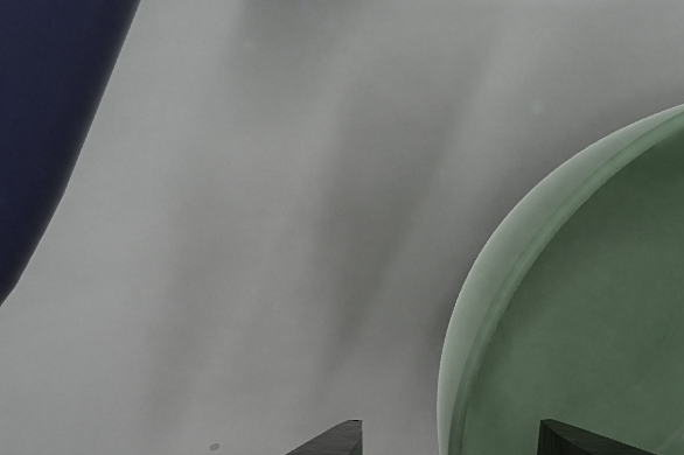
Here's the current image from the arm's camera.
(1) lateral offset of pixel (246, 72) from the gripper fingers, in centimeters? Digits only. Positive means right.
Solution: -4.1
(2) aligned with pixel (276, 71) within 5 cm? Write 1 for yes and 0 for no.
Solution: 0
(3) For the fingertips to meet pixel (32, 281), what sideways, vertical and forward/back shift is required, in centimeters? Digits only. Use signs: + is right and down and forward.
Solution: -8.6, -2.0, 2.5
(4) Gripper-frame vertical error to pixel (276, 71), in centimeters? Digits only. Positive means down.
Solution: -6.2
